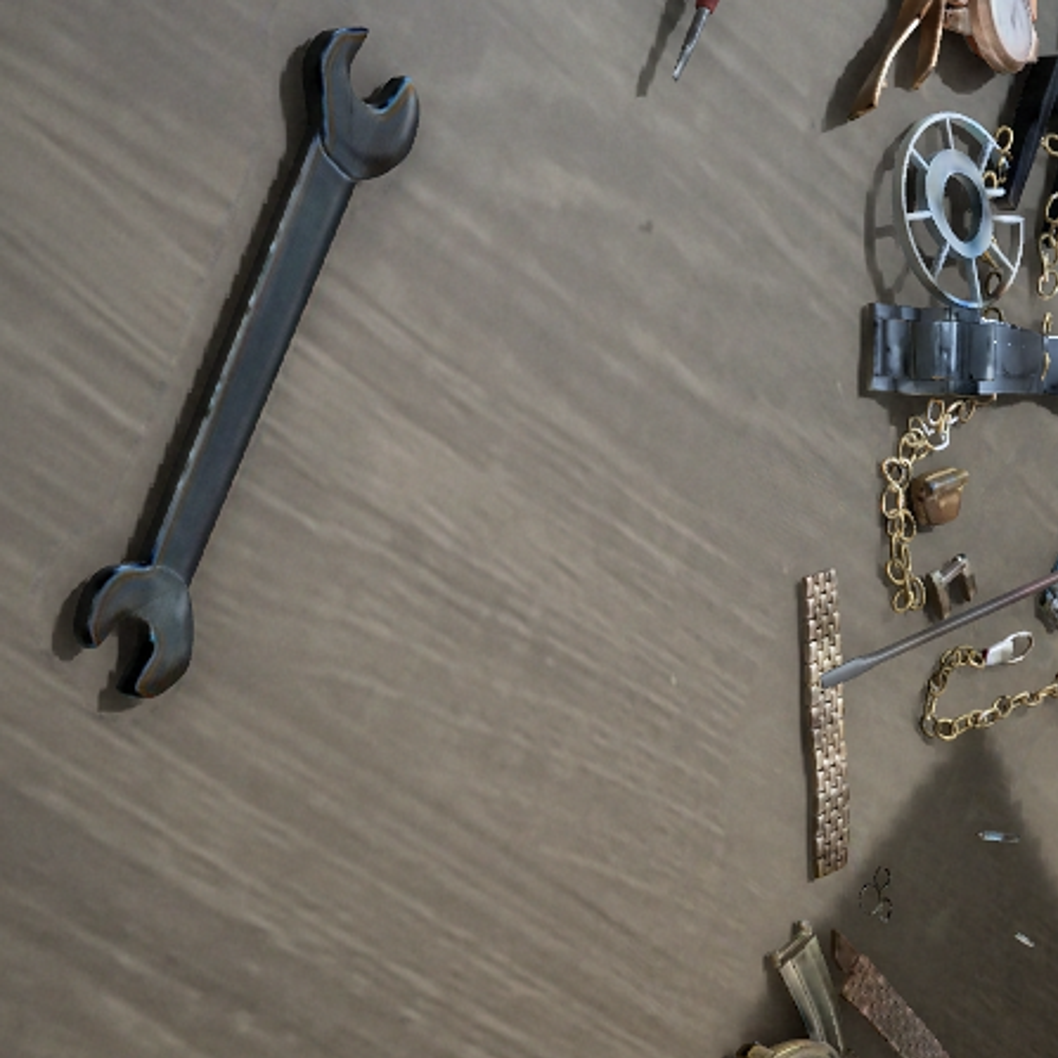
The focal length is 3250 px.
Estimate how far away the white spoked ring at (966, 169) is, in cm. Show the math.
True size ≈ 4.5 cm
Edges: (924, 118), (985, 307)
Size in pixels = √((985 − 924)² + (307 − 118)²) = 199 px
Depth = focal length × true size ÷ size in pixels = 3250 × 4.5 ÷ 199 = 73.5 cm
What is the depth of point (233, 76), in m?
0.59
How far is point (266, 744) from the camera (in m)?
0.60
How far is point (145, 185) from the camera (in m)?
0.58
